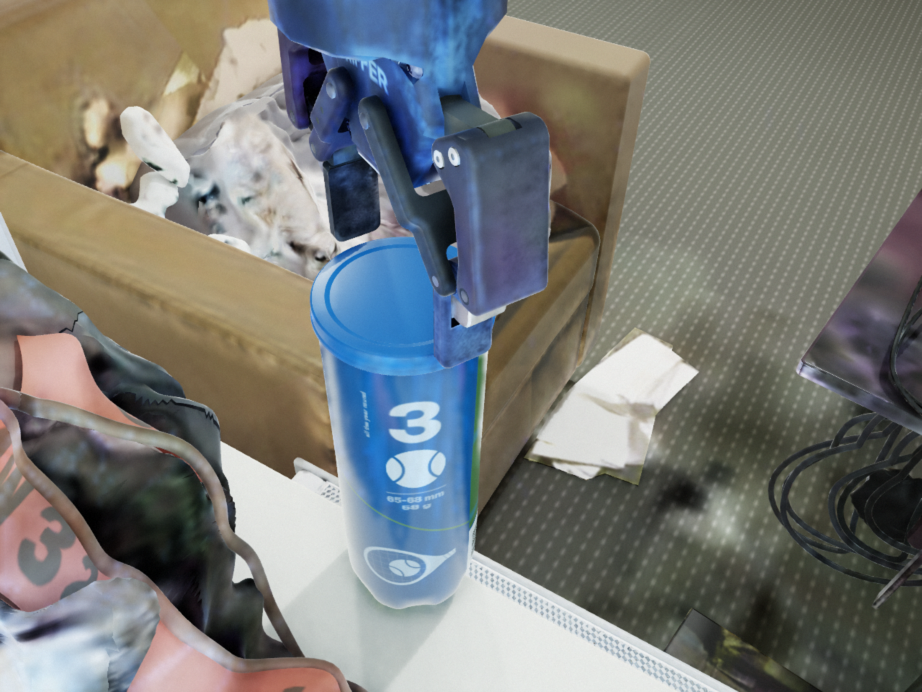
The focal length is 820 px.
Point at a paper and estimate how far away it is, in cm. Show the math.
Location: (606, 397)
Opposite edges: (571, 387), (651, 430)
Size in the image = sqrt((651 - 571)**2 + (430 - 387)**2) = 91 px
Actual size ~ 18.1 cm
Distance = focal length * actual size / size in the image = 820 * 18.1 / 91 = 163.1 cm
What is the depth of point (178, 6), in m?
1.130
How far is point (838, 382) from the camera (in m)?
0.662
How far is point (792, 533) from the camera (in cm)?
91.3
